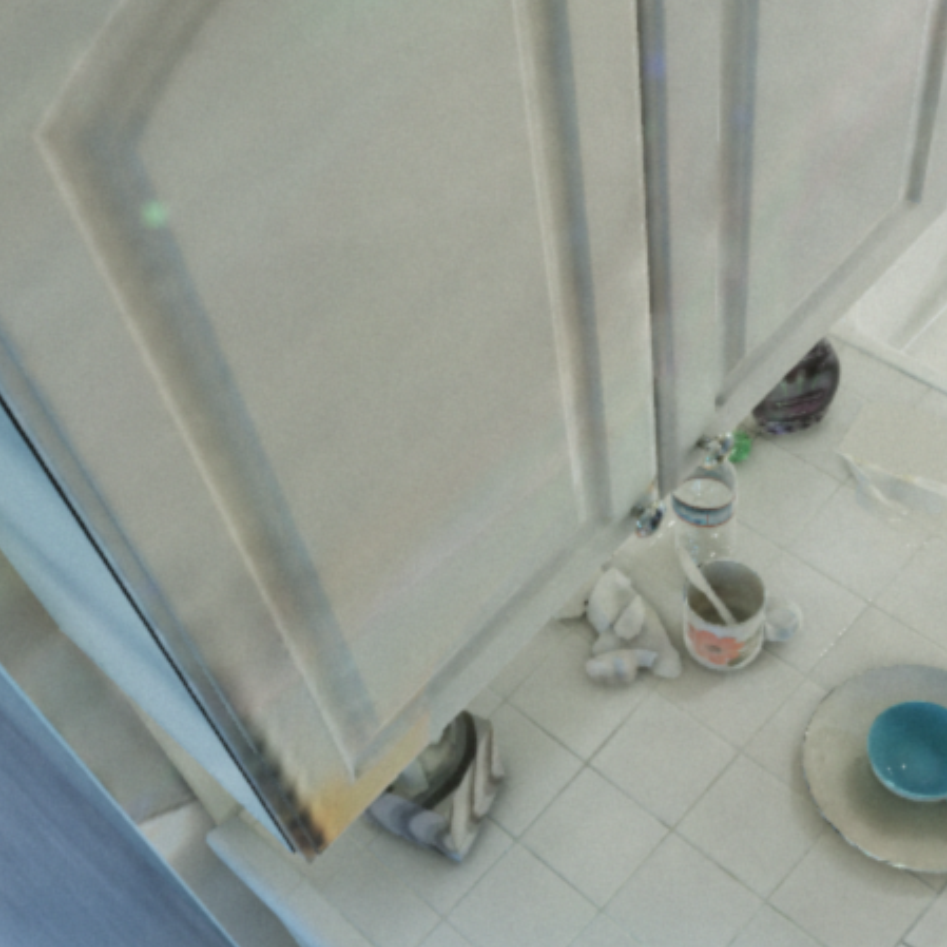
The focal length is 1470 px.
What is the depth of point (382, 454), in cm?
81.4
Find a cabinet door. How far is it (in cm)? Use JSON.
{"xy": [222, 241], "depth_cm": 62.9}
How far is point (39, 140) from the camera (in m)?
0.535
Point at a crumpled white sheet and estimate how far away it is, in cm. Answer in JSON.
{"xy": [633, 625], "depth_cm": 159.5}
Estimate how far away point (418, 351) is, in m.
0.783
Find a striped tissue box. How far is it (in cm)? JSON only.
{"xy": [475, 766], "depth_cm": 145.9}
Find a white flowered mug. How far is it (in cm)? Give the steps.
Location: (735, 578)
Opposite edges: (691, 654), (763, 583)
Span in the image = sqrt((763 - 691)**2 + (654 - 583)**2) = 101 px
True span ~ 11.3 cm
Distance = focal length * true span / span in the image = 1470 * 11.3 / 101 = 164.5 cm
